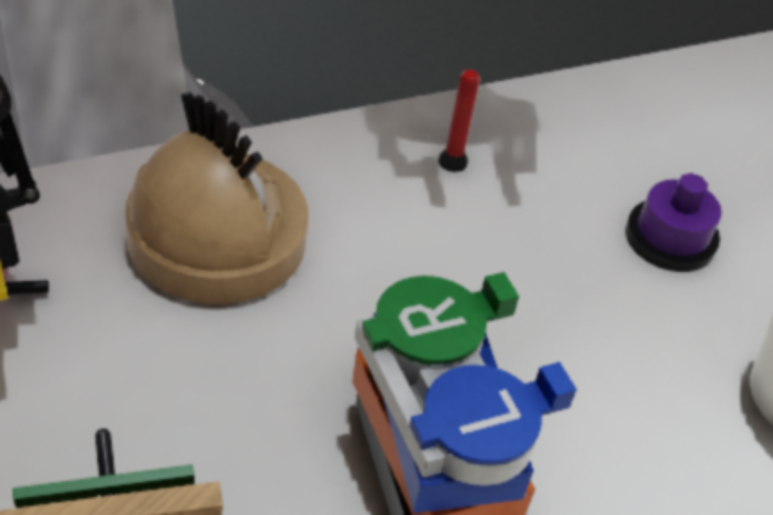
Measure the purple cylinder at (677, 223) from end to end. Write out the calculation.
Real size ≈ 4.1 cm
Edge pixels: (666, 252), (696, 174)
Size in the image = √((696 - 666)² + (252 - 174)²) = 84 px
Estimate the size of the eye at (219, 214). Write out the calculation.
Real size ≈ 8.8 cm
Edge pixels: (139, 169), (302, 260)
Size in the image = √((302 - 139)² + (260 - 169)²) = 187 px
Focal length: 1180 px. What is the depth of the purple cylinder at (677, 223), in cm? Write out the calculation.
Distance = focal length · real size / size in the image = 1180 · 4.1 / 84 = 57.6 cm
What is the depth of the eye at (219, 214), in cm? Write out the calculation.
Distance = focal length · real size / size in the image = 1180 · 8.8 / 187 = 55.5 cm
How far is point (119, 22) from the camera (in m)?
1.156
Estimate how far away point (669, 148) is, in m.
0.669
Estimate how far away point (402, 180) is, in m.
0.630
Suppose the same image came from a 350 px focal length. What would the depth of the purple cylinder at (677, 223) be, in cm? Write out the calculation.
Distance = focal length · real size / size in the image = 350 · 4.1 / 84 = 17.1 cm
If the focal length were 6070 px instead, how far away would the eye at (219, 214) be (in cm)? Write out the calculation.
Distance = focal length · real size / size in the image = 6070 · 8.8 / 187 = 285.6 cm
